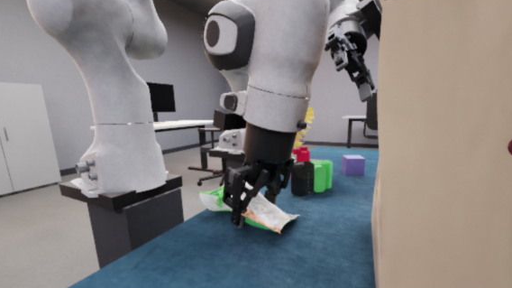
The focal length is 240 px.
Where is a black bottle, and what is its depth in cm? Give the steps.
Position in the image: (298, 168)
Edges: (302, 161), (302, 196)
Apparent size = 196 - 161 = 35 px
Actual size ~ 7.5 cm
Distance = focal length * actual size / apparent size = 240 * 7.5 / 35 = 51.4 cm
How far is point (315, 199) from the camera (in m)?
0.506
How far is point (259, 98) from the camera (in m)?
0.308
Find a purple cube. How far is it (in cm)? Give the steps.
Position in the image: (349, 164)
Edges: (341, 165), (364, 165)
Apparent size = 364 - 341 = 23 px
Actual size ~ 6.2 cm
Distance = focal length * actual size / apparent size = 240 * 6.2 / 23 = 64.7 cm
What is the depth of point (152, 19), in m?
0.511
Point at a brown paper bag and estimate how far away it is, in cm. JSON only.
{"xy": [451, 108], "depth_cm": 16.8}
